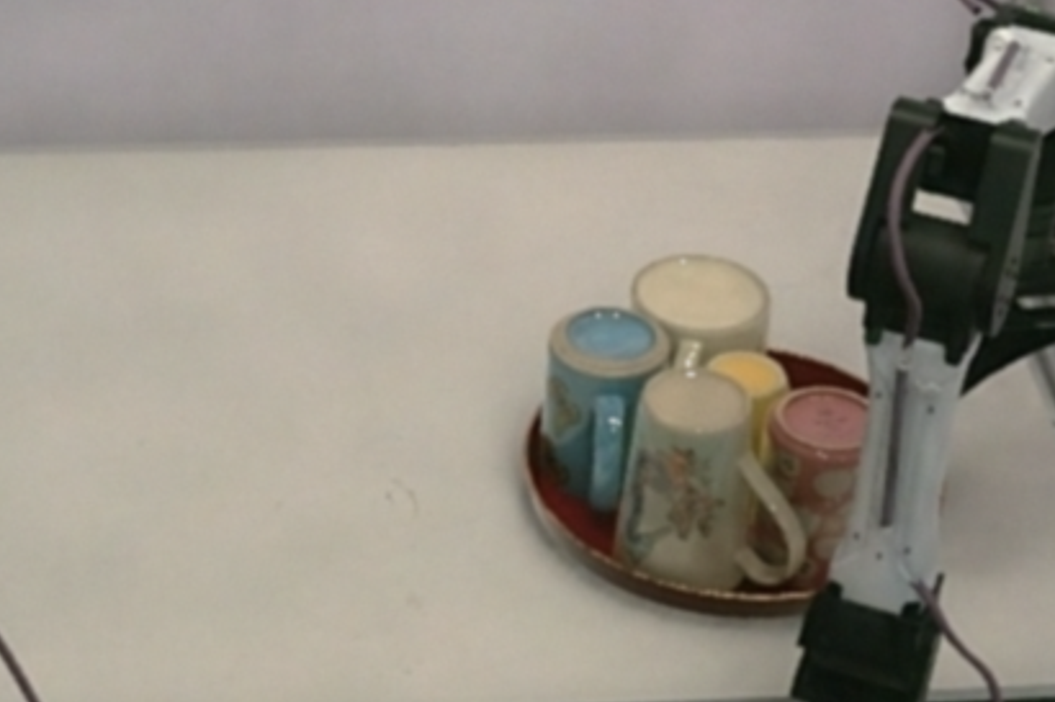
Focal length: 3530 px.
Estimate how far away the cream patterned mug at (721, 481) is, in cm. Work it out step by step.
Physical size ≈ 10.4 cm
Edge pixels: (628, 465), (779, 492)
Size in pixels = sqrt((779 - 628)^2 + (492 - 465)^2) = 153 px
Distance from the camera = focal length * physical size / size in pixels = 3530 * 10.4 / 153 = 239.9 cm
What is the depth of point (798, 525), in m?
2.398
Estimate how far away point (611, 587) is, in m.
2.435
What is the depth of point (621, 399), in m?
2.459
